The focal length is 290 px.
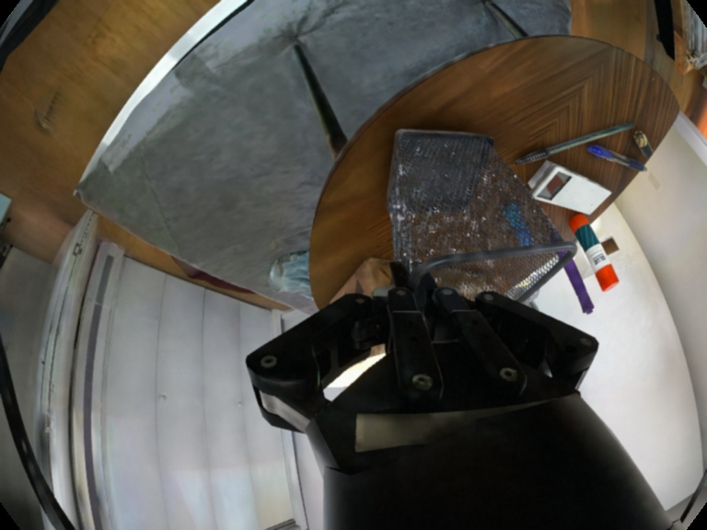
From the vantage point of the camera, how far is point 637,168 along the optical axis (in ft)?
0.701

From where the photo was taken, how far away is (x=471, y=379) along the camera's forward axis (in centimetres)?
7.6

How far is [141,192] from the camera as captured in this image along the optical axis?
700 millimetres

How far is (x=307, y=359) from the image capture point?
8.4cm

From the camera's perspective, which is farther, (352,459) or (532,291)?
(532,291)

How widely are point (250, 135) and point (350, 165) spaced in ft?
1.866

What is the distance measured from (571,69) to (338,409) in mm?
254

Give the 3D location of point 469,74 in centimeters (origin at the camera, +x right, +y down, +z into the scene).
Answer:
(7.5, -12.3, 15.2)

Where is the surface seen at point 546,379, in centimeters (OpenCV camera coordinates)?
(6.2, 3.7, 7.5)

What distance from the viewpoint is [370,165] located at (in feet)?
0.707

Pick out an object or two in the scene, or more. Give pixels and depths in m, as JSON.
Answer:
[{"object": "glue stick", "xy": [595, 249], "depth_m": 0.276}, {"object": "mesh pen holder", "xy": [416, 192], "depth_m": 0.223}, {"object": "thin dark pen", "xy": [626, 125], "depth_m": 0.170}, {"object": "white remote", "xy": [559, 191], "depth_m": 0.238}, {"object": "purple marker", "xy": [578, 289], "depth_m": 0.291}]

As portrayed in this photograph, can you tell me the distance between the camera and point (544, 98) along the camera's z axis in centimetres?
16.5

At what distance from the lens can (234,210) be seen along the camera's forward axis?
858 millimetres

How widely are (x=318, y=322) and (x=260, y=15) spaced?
641 millimetres

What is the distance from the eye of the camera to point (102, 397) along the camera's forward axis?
1156mm

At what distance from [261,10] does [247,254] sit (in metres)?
0.828

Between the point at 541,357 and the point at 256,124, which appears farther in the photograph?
the point at 256,124
